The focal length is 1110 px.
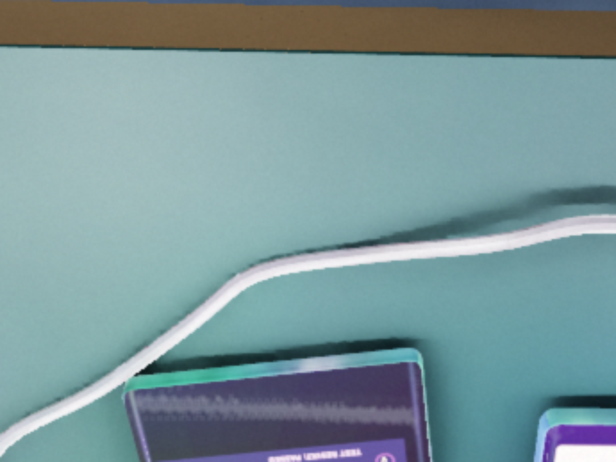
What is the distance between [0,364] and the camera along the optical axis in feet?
0.89

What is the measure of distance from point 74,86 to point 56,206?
0.097 feet

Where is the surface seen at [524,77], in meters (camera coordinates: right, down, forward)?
(0.045, -0.032, 0.237)

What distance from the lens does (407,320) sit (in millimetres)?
266

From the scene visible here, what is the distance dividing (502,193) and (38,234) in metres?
0.11

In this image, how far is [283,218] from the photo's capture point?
253 mm

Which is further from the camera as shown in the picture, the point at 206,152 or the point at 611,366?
the point at 611,366

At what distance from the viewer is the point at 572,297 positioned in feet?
0.86

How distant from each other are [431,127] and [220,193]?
1.93 inches

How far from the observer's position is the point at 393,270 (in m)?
0.26

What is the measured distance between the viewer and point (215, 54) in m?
0.23

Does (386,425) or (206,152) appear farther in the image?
(386,425)

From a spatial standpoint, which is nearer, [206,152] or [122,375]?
[206,152]

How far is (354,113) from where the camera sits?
0.24m

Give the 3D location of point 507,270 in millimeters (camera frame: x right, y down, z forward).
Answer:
(46, 9, 259)

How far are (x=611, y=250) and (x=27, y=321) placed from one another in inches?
5.49

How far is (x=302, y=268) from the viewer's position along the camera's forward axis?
10.04 inches

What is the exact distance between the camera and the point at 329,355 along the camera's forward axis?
271mm

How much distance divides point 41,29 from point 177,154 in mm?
41

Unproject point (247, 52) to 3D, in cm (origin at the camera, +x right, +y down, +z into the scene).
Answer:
(-1.3, -3.8, 23.5)

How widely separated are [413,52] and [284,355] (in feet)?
0.27
